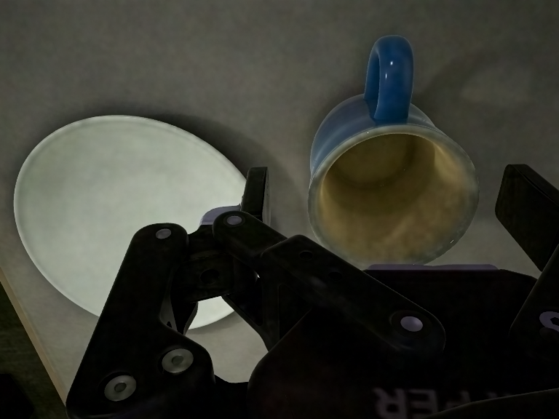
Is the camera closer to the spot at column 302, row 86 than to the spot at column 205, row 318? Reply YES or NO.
YES
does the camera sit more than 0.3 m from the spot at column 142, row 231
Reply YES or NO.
NO
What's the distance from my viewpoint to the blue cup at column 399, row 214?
0.194 m
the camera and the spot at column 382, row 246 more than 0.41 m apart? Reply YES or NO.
NO
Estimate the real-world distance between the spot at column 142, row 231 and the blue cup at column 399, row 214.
0.123 m
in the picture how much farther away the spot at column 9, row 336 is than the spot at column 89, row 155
0.725 m
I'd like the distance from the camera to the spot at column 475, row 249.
0.244 m
